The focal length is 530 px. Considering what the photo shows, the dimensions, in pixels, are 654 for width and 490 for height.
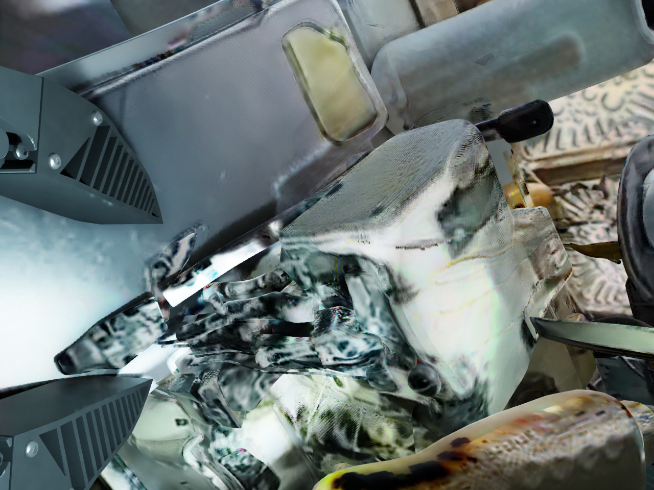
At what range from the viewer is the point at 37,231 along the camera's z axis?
0.170 m

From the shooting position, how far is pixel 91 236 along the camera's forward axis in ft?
0.590

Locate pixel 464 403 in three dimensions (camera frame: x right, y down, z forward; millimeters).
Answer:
(34, 39, 131)

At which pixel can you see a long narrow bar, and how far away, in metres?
(632, 340), 0.133 metres

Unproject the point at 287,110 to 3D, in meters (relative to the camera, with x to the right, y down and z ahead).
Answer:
(-0.017, -0.059, 0.232)

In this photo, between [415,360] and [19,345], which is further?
[19,345]

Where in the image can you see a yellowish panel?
(349, 119)

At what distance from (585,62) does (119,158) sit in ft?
0.785

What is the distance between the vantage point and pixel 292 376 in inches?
7.98

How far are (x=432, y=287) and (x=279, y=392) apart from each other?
100 millimetres

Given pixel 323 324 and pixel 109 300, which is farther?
pixel 109 300

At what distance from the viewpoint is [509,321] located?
0.496ft

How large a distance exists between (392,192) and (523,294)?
0.058 meters

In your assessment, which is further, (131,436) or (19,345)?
(131,436)

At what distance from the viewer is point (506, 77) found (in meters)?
0.303

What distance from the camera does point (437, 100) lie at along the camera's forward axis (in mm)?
342

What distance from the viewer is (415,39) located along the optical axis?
35.3cm

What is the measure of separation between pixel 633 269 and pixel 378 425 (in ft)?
0.908

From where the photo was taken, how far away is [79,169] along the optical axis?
0.435 feet
